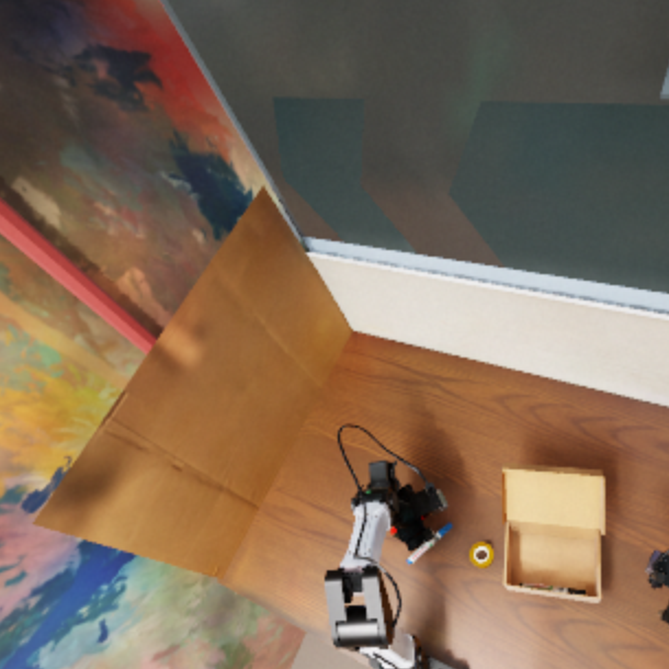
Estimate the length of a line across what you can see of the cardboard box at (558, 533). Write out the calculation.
Physical size ≈ 22.4 cm
Edges: (506, 533), (605, 533)
Size in pixels = 605 - 506 = 99 px
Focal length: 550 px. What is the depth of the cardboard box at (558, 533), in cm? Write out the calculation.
Distance = focal length · physical size / size in pixels = 550 · 22.4 / 99 = 124.4 cm
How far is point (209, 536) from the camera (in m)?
1.36
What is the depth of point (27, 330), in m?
0.89
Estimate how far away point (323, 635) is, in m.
1.30
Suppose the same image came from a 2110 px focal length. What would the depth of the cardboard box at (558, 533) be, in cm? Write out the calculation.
Distance = focal length · physical size / size in pixels = 2110 · 22.4 / 99 = 477.4 cm
